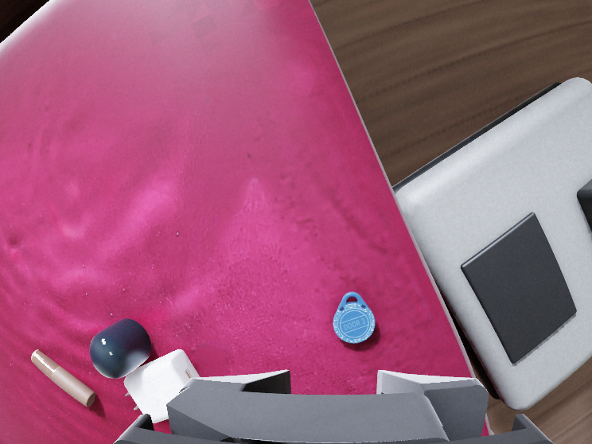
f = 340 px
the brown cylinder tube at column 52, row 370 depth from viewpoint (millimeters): 230
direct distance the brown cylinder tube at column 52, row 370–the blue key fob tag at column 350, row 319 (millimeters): 261
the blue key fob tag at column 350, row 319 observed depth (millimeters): 208
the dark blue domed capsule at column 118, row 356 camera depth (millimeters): 193
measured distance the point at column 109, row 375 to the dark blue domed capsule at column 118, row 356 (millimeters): 17
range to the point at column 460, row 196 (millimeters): 445
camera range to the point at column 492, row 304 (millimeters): 436
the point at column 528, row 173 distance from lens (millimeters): 431
